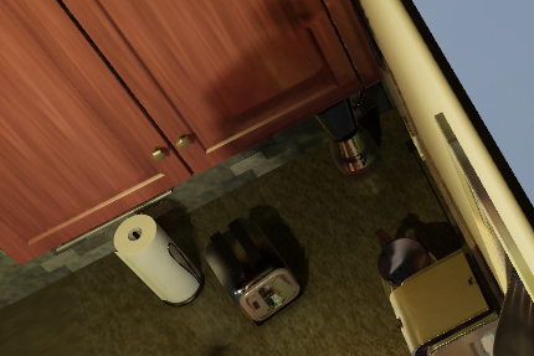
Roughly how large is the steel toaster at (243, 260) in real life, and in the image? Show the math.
Actual size ~ 25.7 cm
Opposite edges: (223, 232), (280, 311)
Size in pixels = sqrt((280 - 223)**2 + (311 - 232)**2) = 97 px
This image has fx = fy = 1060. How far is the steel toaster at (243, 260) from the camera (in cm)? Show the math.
Depth = focal length * actual size / size in pixels = 1060 * 25.7 / 97 = 280.8 cm
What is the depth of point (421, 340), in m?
2.251
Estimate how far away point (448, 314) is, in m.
2.258
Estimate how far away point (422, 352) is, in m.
2.278
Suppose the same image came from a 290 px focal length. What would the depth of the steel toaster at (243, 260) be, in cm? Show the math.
Depth = focal length * actual size / size in pixels = 290 * 25.7 / 97 = 76.8 cm
